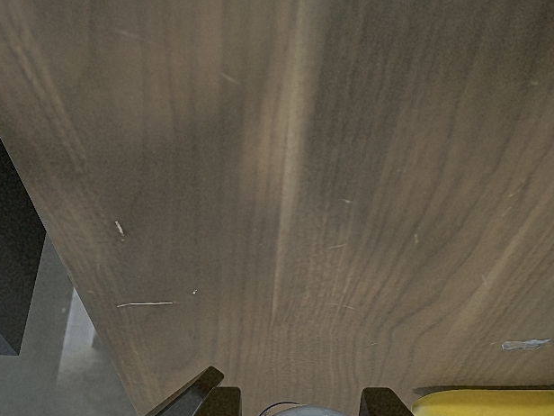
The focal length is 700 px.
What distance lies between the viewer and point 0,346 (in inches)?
18.37

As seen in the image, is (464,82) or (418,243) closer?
(464,82)

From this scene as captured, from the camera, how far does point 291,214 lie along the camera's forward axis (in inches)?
12.08

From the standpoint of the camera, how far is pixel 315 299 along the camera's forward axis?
1.261ft

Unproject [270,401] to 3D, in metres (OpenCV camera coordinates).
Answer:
(-0.005, 0.152, 0.555)

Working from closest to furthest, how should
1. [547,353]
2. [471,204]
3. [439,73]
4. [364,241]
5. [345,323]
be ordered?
[439,73]
[471,204]
[364,241]
[345,323]
[547,353]

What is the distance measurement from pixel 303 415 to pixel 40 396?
35.73 inches

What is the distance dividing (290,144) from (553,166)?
102mm

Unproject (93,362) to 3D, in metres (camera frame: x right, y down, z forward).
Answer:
(-0.243, 0.204, 0.928)

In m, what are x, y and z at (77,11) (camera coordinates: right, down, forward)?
(-0.059, -0.059, 0.207)

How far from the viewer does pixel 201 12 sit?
20.6 centimetres

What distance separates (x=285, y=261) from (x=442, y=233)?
0.252 feet

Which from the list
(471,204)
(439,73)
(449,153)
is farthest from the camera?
(471,204)

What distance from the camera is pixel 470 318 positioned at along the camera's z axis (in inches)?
15.83

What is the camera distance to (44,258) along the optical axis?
100.2 centimetres

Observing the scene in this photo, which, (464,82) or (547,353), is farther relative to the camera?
(547,353)

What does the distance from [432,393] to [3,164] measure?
343 millimetres

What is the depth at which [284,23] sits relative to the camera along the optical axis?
210 millimetres

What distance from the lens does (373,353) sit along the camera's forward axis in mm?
456

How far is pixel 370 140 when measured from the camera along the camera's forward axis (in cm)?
25.9

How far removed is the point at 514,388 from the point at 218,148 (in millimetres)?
349

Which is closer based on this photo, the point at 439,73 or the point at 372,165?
the point at 439,73

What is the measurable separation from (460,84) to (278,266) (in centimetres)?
15.0
